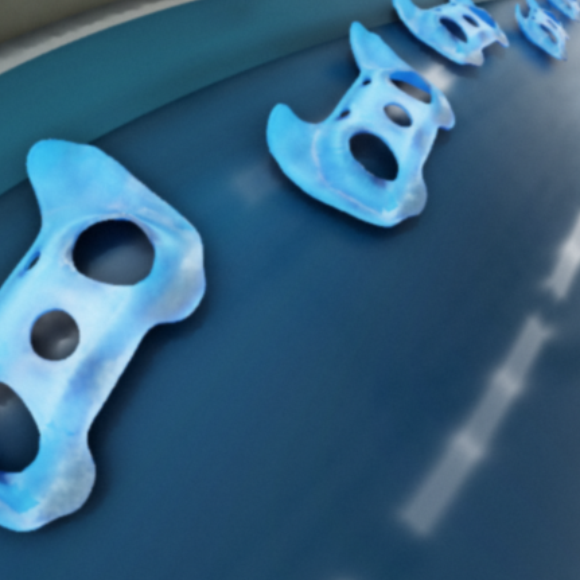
Of the point at x=39, y=512 and the point at x=276, y=502, the one with the larger depth is the point at x=276, y=502.
In this image, the depth of the blue controller shell located at x=89, y=374 is roughly 13.8 centimetres.
From the viewpoint of this photo, the point at x=86, y=538 is 13.6 centimetres away.
Between the point at x=178, y=487 and the point at x=132, y=27, the one that lies farther from the camera is the point at x=132, y=27.
Out of the point at x=524, y=178 and the point at x=569, y=111, closest to the camera is the point at x=524, y=178.
The direct distance between the blue controller shell located at x=89, y=374 and the point at x=524, y=178 works out to 31.5 centimetres.
